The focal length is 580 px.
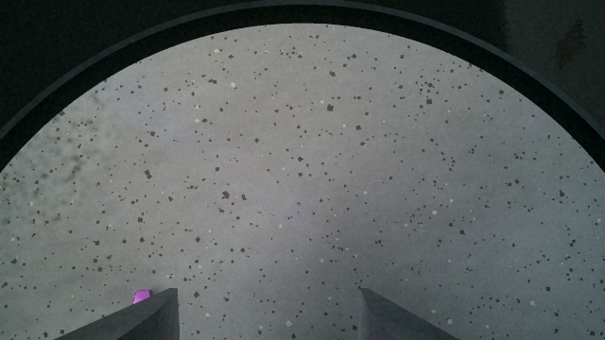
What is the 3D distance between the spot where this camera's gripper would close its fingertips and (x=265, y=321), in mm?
106

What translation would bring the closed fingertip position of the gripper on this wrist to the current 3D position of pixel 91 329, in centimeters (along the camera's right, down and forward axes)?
(-2.5, -0.6, -2.6)

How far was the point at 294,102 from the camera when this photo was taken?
23.1cm

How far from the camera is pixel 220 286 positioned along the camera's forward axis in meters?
0.22

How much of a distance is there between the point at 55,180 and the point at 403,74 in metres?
0.14

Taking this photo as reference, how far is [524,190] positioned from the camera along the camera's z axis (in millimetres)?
223

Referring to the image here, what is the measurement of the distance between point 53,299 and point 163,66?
99mm

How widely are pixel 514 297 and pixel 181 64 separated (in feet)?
0.52

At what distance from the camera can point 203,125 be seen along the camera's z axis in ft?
0.75

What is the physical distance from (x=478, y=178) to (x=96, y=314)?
15.3 centimetres

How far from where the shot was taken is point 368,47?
236 millimetres

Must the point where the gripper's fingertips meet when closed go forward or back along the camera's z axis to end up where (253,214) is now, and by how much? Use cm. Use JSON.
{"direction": "forward", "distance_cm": 11.1}

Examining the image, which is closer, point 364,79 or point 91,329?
point 91,329

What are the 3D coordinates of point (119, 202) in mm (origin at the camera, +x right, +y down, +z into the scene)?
(-71, 13, 224)

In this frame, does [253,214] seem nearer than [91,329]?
No

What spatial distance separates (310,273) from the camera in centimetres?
21.7

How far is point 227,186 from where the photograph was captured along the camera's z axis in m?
0.22

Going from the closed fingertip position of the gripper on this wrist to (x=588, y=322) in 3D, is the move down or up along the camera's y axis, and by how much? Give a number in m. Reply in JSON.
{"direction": "down", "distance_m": 0.027}

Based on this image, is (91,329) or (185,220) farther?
(185,220)

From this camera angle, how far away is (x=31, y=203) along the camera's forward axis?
22.4cm

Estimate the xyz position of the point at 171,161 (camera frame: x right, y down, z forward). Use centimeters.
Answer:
(-5.1, -0.3, 22.7)

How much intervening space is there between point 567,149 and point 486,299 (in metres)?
0.07

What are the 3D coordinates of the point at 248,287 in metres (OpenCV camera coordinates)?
(-0.020, 0.044, 0.216)

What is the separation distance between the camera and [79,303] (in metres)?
0.22
